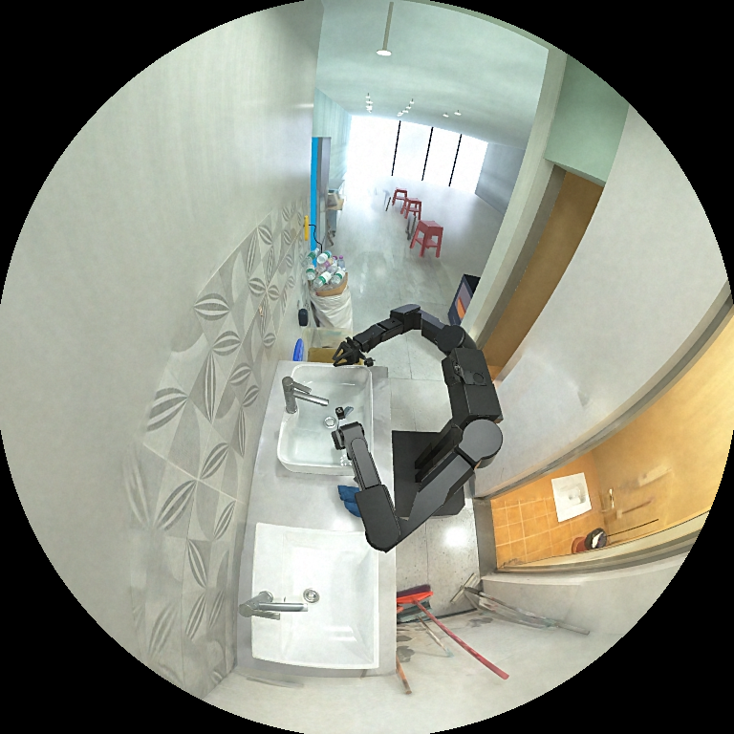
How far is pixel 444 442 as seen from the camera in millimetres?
1216

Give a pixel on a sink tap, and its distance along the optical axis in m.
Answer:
[267,598], 0.510 m

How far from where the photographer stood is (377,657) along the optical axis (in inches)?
17.20

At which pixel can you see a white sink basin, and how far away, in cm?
(321, 372), 120.4 cm

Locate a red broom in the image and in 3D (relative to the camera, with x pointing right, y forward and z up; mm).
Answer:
(406, 598), at (241, 1097, -1410)

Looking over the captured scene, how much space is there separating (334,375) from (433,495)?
0.768 m

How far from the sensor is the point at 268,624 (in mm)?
477

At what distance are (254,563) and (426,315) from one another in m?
1.201

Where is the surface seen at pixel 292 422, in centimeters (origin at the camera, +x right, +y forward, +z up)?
(-31.4, 103.9, -23.7)

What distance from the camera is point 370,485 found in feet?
2.089

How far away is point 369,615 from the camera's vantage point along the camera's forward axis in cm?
56.4

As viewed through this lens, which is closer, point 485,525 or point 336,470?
point 336,470

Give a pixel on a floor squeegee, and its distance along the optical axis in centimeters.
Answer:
[459,593], 117.4 centimeters

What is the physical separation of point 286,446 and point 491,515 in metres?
1.637

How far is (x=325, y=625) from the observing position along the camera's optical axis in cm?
56.5

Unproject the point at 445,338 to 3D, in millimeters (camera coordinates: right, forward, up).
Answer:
(291, 912, 104)

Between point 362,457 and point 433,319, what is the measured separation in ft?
2.203

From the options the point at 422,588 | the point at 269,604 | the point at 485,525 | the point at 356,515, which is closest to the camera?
the point at 269,604

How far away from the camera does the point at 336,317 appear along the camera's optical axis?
6.567 ft

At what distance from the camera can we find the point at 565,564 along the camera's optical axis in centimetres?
79.1

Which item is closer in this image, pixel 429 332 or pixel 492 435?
pixel 492 435
